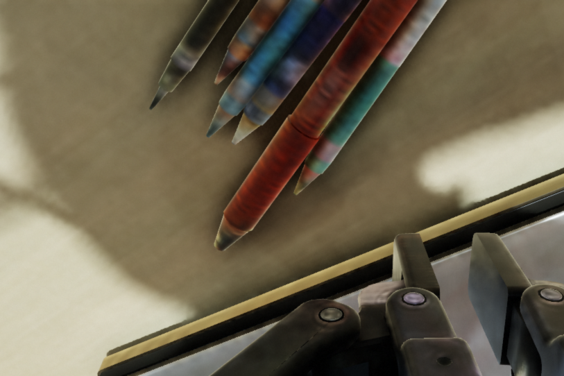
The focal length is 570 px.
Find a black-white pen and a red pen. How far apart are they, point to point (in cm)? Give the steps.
Black-white pen: at (208, 23), depth ≈ 17.8 cm
Red pen: at (325, 107), depth ≈ 18.9 cm
Gap across the image ≈ 4.3 cm
Depth gap = 18.9 - 17.8 = 1.1 cm
Total distance = √(gap across the image² + depth gap²) = √(4.3² + 1.1²) = 4.4 cm
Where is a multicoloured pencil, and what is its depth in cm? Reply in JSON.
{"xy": [258, 25], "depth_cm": 17.9}
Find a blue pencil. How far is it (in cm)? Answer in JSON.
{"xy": [302, 12], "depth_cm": 17.7}
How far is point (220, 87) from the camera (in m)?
0.20
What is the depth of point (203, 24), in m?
0.18
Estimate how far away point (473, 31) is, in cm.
19.0
